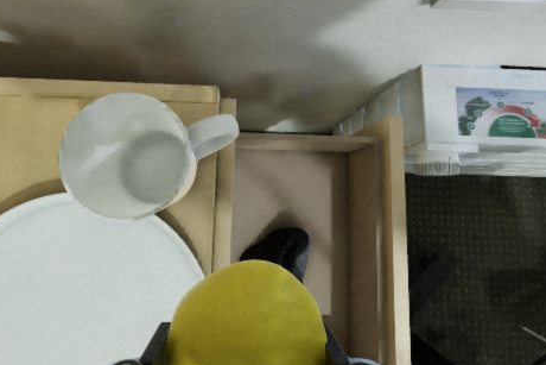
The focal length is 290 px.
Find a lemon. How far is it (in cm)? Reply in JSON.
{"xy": [237, 351], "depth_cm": 10.6}
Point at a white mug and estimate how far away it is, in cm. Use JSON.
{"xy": [125, 150], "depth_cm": 29.3}
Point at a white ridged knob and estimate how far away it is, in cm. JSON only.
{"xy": [431, 167], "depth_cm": 45.8}
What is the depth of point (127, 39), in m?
0.421
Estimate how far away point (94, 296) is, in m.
0.283
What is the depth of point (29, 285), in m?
0.283
